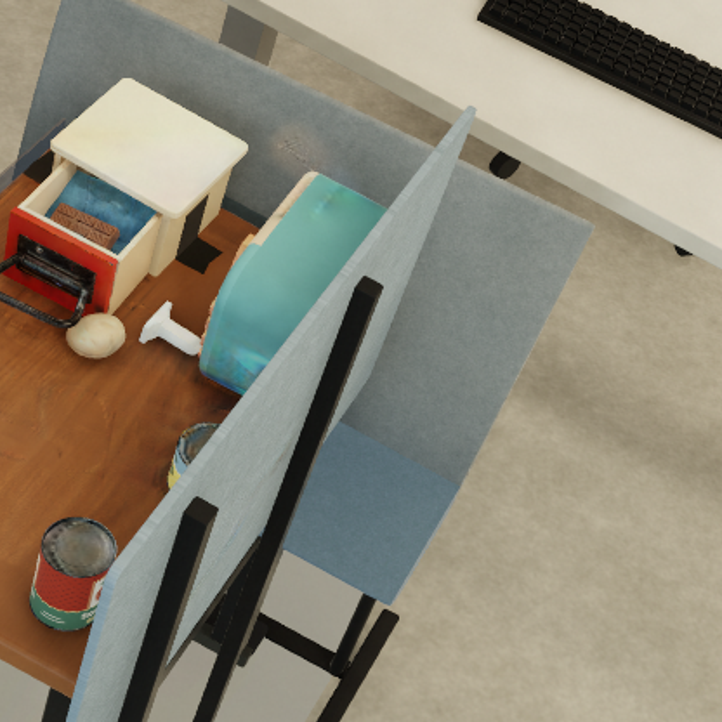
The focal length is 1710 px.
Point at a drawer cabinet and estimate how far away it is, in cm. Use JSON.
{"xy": [108, 136], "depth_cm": 171.4}
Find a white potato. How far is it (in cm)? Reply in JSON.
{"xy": [98, 327], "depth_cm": 163.3}
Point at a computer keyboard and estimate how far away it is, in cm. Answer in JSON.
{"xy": [542, 26], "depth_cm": 214.1}
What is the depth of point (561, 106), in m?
2.078
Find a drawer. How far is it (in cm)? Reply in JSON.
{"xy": [37, 262], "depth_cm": 164.3}
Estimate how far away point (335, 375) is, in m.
1.564
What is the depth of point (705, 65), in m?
2.210
